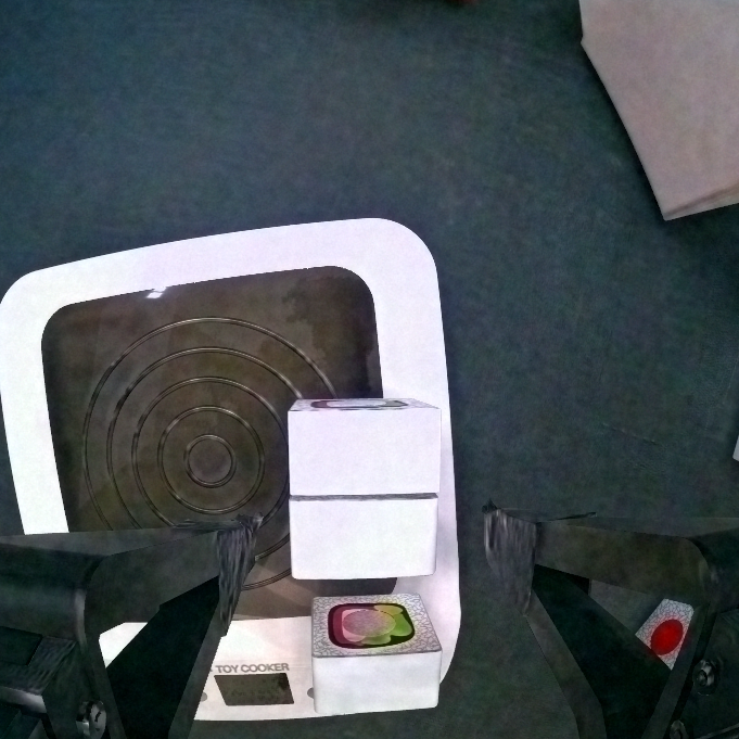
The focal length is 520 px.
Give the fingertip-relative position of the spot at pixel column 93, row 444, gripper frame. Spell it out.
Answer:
nine centimetres left, one centimetre up, three centimetres forward
